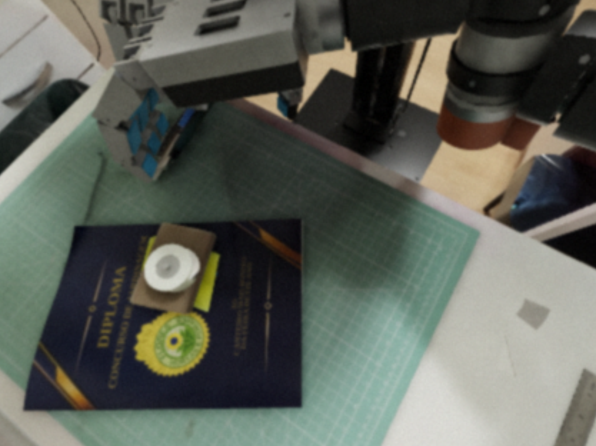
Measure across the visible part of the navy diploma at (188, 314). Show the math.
Actual size ≈ 31.1 cm
Edges: (47, 316), (301, 313)
Apparent size = √((301 − 47)² + (316 − 313)²) = 254 px
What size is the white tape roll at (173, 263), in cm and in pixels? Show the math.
Actual size ≈ 5.4 cm
Edges: (172, 244), (172, 291)
Apparent size = 291 − 244 = 47 px
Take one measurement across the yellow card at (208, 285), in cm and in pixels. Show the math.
Actual size ≈ 7.1 cm
Edges: (200, 310), (218, 254)
Apparent size = √((218 − 200)² + (310 − 254)²) = 59 px
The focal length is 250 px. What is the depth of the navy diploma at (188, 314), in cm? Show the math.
Distance from the camera = focal length × actual size ÷ apparent size = 250 × 31.1 ÷ 254 = 30.6 cm
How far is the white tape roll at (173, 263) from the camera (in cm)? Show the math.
Distance from the camera = focal length × actual size ÷ apparent size = 250 × 5.4 ÷ 47 = 28.7 cm
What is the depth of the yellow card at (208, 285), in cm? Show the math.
Distance from the camera = focal length × actual size ÷ apparent size = 250 × 7.1 ÷ 59 = 30.1 cm
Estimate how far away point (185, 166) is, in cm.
37.2
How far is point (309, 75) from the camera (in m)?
1.458
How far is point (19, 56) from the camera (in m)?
0.701
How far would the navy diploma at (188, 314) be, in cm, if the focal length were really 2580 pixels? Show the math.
Distance from the camera = focal length × actual size ÷ apparent size = 2580 × 31.1 ÷ 254 = 315.9 cm
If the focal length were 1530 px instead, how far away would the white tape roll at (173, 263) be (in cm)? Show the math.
Distance from the camera = focal length × actual size ÷ apparent size = 1530 × 5.4 ÷ 47 = 175.8 cm
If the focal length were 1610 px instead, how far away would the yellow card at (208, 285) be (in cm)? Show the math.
Distance from the camera = focal length × actual size ÷ apparent size = 1610 × 7.1 ÷ 59 = 193.7 cm
